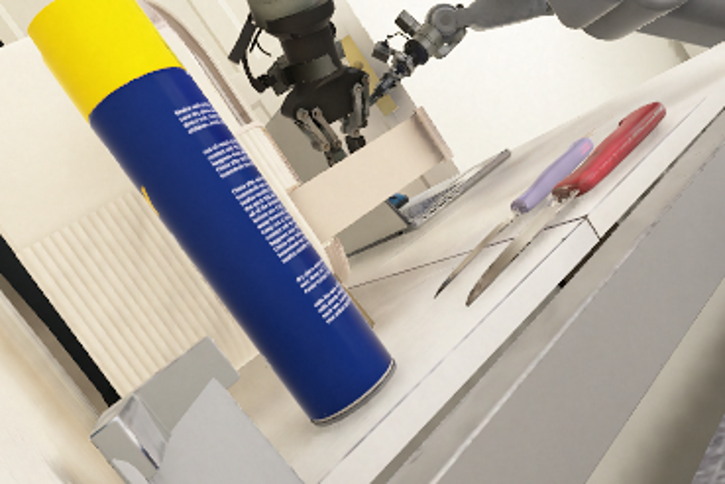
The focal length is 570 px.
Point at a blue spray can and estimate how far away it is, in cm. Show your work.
Pixel: (232, 256)
Endpoints: (126, 82), (366, 403)
Span in the image = √((366 − 126)² + (403 − 82)²) = 401 px
Physical span ≈ 19.9 cm
Distance from the camera = focal length × physical span ÷ span in the image = 570 × 19.9 ÷ 401 = 28.3 cm
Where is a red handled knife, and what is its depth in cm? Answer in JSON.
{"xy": [580, 181], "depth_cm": 40.9}
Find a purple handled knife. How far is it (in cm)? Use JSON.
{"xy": [547, 183], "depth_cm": 48.2}
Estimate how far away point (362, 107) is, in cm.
57.1
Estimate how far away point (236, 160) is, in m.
0.29
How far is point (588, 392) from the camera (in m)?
0.28
